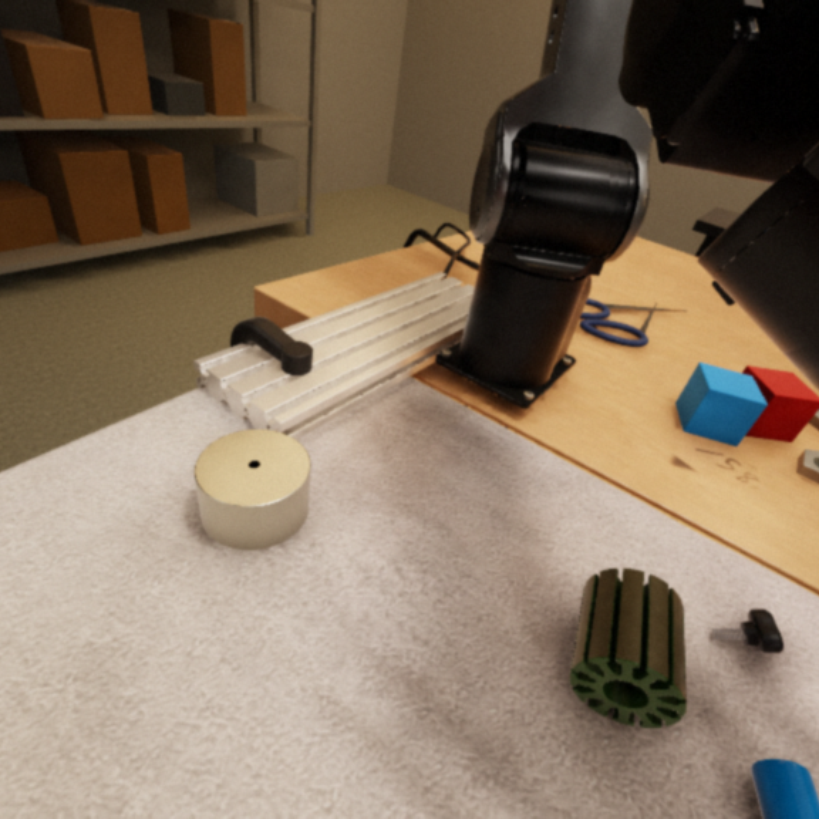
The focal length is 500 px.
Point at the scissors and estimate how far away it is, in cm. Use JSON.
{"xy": [587, 324], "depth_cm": 48.2}
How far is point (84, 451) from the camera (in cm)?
25.6
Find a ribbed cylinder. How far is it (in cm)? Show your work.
Position in the image: (639, 659)
Opposite edges: (573, 648), (685, 648)
Size in the image = 685 − 573 = 112 px
Physical size ≈ 4.0 cm
Depth = focal length × physical size / size in the image = 500 × 4.0 / 112 = 17.9 cm
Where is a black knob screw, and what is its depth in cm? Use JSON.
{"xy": [757, 634], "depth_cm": 22.1}
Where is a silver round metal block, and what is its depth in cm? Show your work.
Position in the image: (252, 485)
Opposite edges: (253, 429), (253, 550)
Size in the image = 550 − 429 = 121 px
Physical size ≈ 5.7 cm
Depth = focal length × physical size / size in the image = 500 × 5.7 / 121 = 23.6 cm
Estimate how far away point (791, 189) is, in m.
0.102
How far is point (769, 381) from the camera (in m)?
0.373
